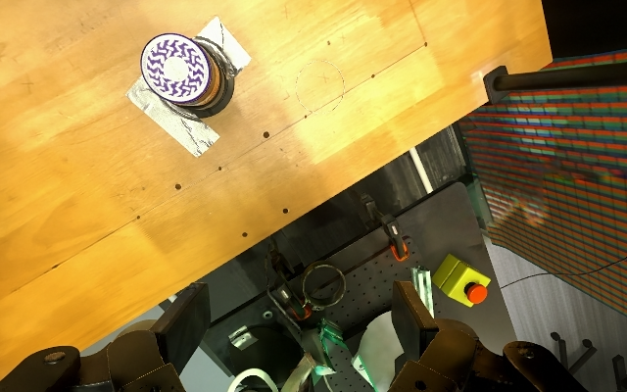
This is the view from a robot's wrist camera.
<question>What's the z-distance of pixel column 251, row 263 from the camera in mm? Use a full sentence.</question>
<answer>Looking through the camera, pixel column 251, row 263 is about 1474 mm away.</answer>
<question>What's the z-distance of the tape roll @ column 339, row 294 from the camera in mm? Use a full sentence.</question>
<answer>Looking through the camera, the tape roll @ column 339, row 294 is about 571 mm away.</answer>
<question>What's the z-distance of pixel column 448, row 153 from the camera in mm? Use a full sentence.</question>
<answer>Looking through the camera, pixel column 448, row 153 is about 1543 mm away.</answer>
<question>What's the z-distance of pixel column 230, row 286 from the camera in mm? Use a full sentence.</question>
<answer>Looking through the camera, pixel column 230, row 286 is about 1486 mm away.</answer>
<question>What's the z-distance of pixel column 544, row 357 from the camera in mm? Use a full sentence.</question>
<answer>Looking through the camera, pixel column 544, row 357 is about 85 mm away.</answer>
<question>What's the z-distance of pixel column 244, row 115 from the camera in mm? Use a full sentence.</question>
<answer>Looking through the camera, pixel column 244, row 115 is about 458 mm away.</answer>
<question>Pixel column 64, row 217 is how far from the camera in mm? Use a full sentence.</question>
<answer>In this image, the depth of pixel column 64, row 217 is roughly 443 mm.</answer>
<question>Pixel column 239, row 136 is how far from the camera in mm? Use a full sentence.</question>
<answer>From the viewpoint of this photo, pixel column 239, row 136 is 465 mm away.</answer>
